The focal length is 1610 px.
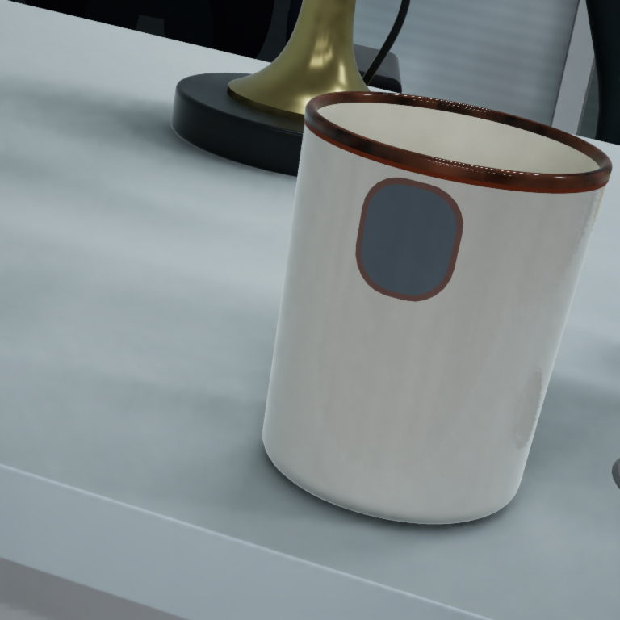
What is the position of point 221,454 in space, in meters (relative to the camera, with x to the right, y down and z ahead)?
(-0.023, 0.038, 0.425)

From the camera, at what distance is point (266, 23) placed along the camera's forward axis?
211.2cm

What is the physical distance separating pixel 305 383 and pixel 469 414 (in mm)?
41

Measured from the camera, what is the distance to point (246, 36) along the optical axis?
2.121 meters

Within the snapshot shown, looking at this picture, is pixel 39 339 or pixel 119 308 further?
pixel 119 308

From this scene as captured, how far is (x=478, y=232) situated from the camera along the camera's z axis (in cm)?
37.3

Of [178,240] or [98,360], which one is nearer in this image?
[98,360]

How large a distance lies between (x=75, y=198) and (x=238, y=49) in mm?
1530

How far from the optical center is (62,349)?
475 millimetres

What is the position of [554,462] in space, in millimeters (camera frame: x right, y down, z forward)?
(70, 43, 461)

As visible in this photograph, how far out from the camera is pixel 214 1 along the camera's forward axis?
2.129 metres

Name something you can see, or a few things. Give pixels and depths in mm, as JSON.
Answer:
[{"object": "white mug", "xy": [427, 190], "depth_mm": 370}]

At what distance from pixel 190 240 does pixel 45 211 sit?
56 millimetres

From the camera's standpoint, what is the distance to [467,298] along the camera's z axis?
379 millimetres

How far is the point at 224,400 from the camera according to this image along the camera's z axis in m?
0.460

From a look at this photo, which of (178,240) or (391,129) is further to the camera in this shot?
(178,240)

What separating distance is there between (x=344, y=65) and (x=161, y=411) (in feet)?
1.147

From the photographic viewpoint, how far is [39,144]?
699mm
